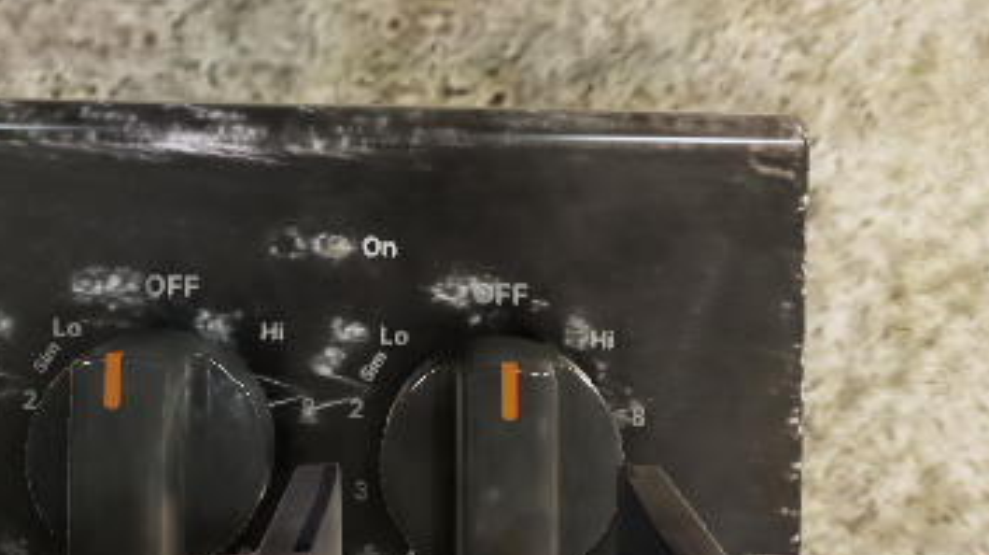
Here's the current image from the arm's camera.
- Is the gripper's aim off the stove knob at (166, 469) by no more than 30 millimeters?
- Nope.
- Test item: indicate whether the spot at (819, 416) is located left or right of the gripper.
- Right.
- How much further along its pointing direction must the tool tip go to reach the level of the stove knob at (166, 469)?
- 1.5 inches.
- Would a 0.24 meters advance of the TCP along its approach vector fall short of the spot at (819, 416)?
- Nope.
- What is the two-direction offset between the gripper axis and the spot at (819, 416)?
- 5.0 inches to the right, then 1.1 inches down.
